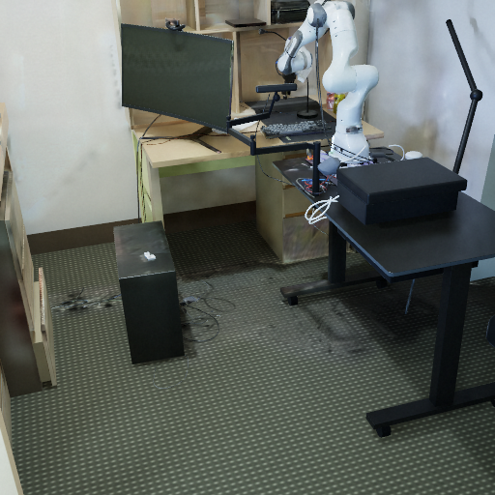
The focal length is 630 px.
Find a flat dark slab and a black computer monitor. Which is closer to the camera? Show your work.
Flat dark slab: pixel (232, 23), depth ≈ 340.1 cm
Black computer monitor: pixel (200, 62), depth ≈ 291.2 cm
Compare the depths: 291.2 < 340.1
Closer: black computer monitor
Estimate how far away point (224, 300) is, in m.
3.297
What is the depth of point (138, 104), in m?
3.220
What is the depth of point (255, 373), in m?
2.736
